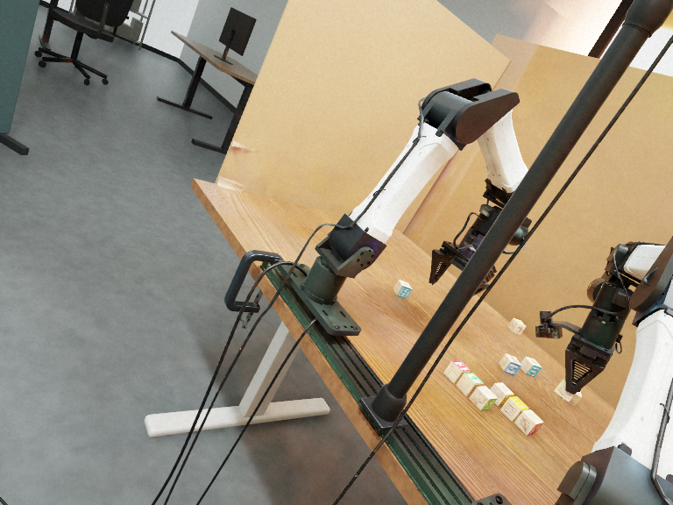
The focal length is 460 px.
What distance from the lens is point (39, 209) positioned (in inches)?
83.01

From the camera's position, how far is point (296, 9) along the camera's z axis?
1.088 metres

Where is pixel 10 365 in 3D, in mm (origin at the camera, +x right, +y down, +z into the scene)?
(-938, 323, 1330)

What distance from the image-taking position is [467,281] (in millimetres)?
555

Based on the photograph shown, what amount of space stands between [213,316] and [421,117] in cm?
150.9

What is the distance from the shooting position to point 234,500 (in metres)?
1.283

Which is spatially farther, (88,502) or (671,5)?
(88,502)

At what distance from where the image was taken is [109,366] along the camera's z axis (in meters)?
1.496

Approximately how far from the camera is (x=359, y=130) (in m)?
1.376

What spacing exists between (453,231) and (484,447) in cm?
96.9

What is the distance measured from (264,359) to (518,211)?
3.683ft

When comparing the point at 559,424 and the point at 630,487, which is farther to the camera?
the point at 559,424

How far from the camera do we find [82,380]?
55.15 inches

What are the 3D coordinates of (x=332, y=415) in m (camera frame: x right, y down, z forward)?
(-0.015, 0.629, 1.793)

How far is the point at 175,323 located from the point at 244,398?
1.634 ft

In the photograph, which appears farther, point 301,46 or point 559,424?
point 301,46

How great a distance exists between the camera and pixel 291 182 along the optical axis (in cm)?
134.9
